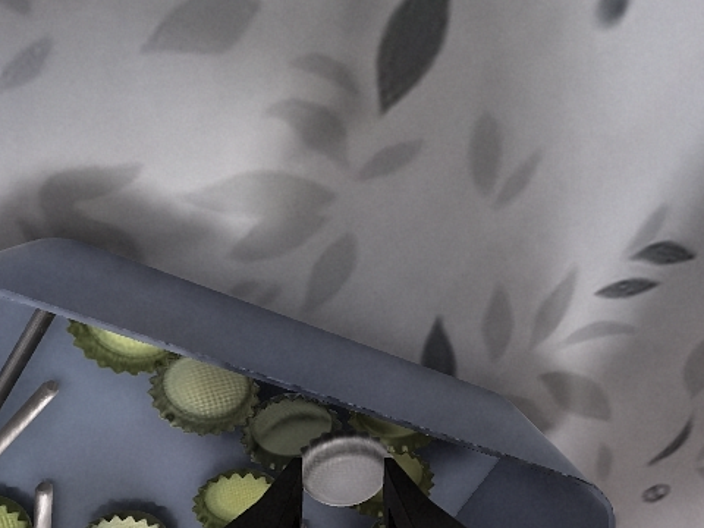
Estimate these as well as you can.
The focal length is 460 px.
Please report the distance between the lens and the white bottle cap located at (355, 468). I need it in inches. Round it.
Approx. 6 inches.
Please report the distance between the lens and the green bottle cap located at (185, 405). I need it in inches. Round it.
Approx. 6 inches.
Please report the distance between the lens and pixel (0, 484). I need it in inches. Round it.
Approx. 6 inches.
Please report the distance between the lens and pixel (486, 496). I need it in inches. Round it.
Approx. 7 inches.
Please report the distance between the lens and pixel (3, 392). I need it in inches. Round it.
Approx. 5 inches.
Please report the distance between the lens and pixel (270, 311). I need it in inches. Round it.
Approx. 5 inches.
